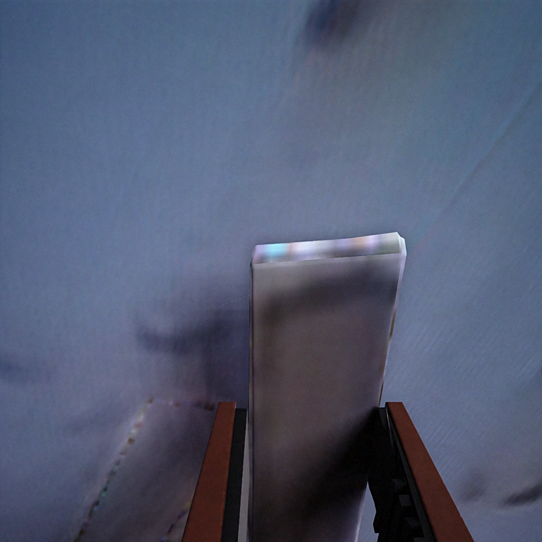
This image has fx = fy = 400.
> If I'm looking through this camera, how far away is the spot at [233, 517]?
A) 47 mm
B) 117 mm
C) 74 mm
C
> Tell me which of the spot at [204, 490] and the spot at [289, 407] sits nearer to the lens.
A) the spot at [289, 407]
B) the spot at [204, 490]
B
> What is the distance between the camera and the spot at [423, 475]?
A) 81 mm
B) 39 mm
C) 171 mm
A
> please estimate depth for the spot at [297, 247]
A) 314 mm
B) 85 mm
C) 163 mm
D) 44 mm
B
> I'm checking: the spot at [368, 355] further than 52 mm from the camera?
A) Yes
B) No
A
